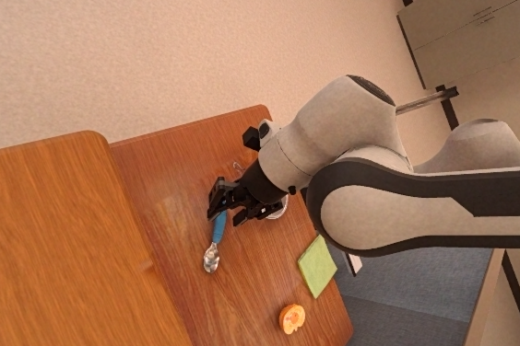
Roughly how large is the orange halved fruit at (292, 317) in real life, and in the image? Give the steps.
Real size ~ 6.1 cm
Endpoints: (279, 324), (304, 312)
Size in pixels = sqrt((304 - 279)**2 + (324 - 312)**2) = 28 px
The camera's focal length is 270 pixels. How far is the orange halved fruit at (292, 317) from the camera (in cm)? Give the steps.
Distance = focal length * real size / size in pixels = 270 * 6.1 / 28 = 58.8 cm
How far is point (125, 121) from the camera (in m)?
1.070
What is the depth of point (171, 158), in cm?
49.5
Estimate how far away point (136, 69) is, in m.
1.144
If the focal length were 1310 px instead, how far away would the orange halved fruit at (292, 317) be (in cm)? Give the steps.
Distance = focal length * real size / size in pixels = 1310 * 6.1 / 28 = 285.4 cm
